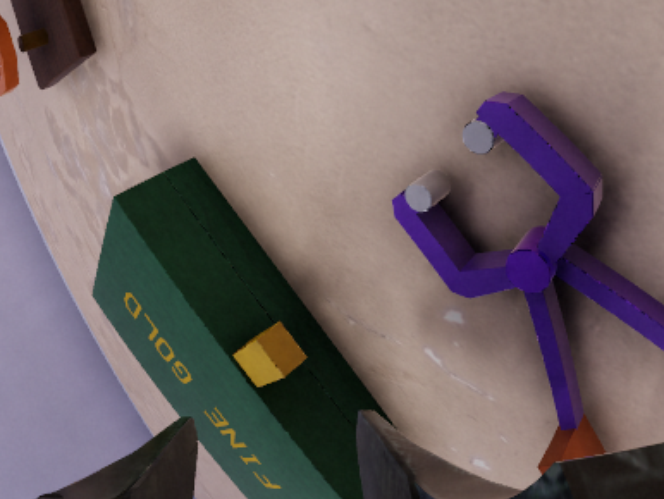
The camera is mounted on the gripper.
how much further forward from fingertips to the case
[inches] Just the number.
1.0
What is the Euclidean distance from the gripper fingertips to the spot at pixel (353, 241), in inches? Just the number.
2.5
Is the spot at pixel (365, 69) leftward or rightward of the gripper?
right
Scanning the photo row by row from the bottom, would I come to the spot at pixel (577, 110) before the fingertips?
No
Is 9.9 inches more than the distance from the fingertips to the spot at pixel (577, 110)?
Yes
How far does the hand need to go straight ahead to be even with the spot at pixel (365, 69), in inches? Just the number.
2.0
